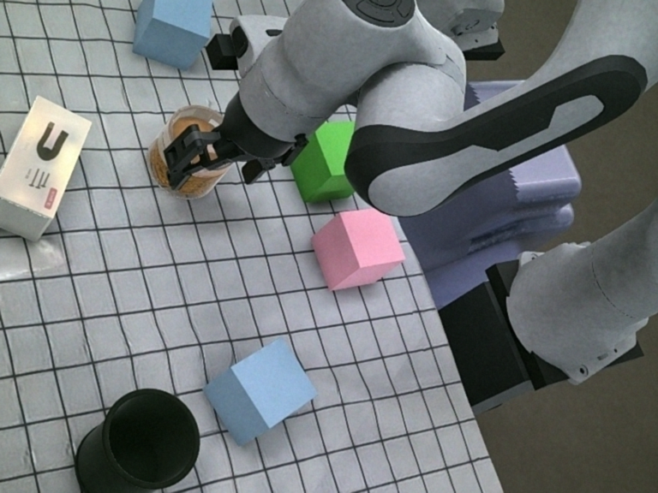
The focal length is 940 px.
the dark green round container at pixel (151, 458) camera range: 90.9 cm
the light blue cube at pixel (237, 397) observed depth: 92.8 cm
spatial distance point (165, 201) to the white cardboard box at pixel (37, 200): 17.3 cm
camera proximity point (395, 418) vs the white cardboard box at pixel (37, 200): the white cardboard box at pixel (37, 200)
